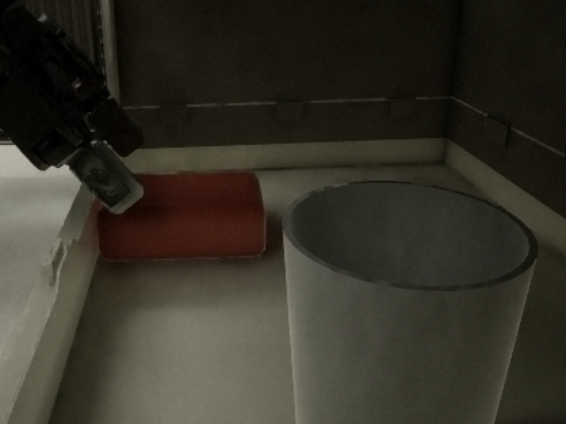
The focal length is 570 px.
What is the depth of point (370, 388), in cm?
14.0
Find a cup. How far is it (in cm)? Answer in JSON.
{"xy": [373, 290], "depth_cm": 12.9}
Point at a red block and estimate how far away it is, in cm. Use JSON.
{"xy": [195, 203], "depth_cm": 33.4}
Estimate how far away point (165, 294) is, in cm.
30.9
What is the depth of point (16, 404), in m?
0.178
